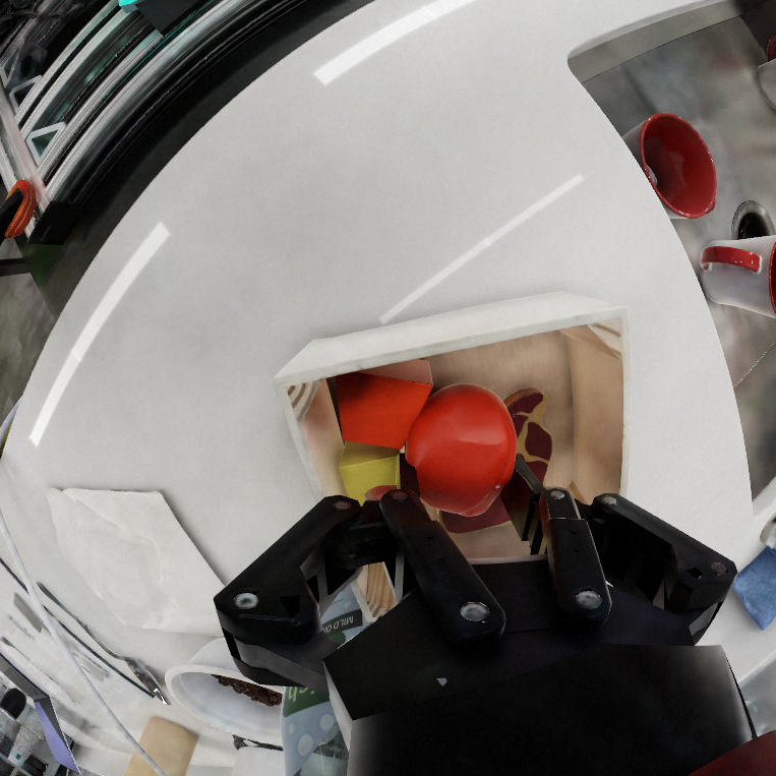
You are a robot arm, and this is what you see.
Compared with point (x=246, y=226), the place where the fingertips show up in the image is lower.
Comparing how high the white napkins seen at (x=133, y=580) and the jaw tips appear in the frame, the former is lower.
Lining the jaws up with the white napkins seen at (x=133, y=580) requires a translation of 24.8cm left and 13.8cm down.
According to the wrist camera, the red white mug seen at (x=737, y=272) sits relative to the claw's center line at 13.1cm up.
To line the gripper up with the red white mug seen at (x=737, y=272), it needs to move 32.5cm right.
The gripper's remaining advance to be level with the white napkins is 4.3cm.
